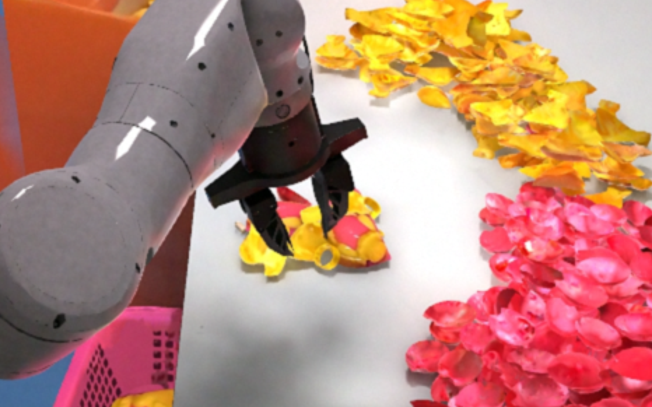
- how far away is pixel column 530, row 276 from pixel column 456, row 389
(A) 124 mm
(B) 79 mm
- (A)
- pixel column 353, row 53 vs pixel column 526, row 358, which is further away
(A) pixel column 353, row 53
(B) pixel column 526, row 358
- (A)
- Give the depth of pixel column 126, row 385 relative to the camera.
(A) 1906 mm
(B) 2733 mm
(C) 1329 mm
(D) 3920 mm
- (C)
